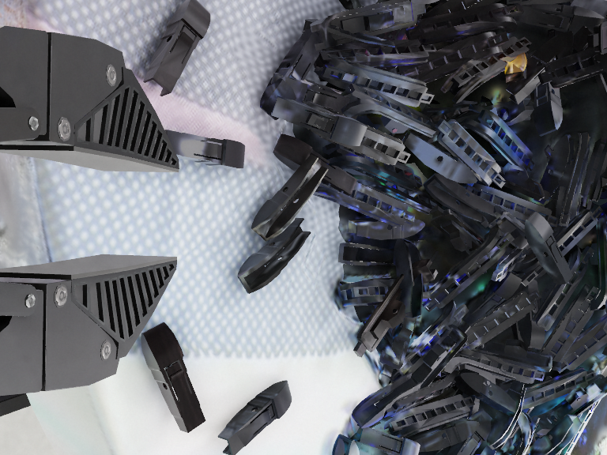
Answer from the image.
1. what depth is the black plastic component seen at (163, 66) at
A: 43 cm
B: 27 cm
B: 27 cm
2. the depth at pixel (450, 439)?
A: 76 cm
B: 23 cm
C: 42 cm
C: 42 cm
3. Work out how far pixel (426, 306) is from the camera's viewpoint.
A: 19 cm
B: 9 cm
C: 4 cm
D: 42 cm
D: 42 cm
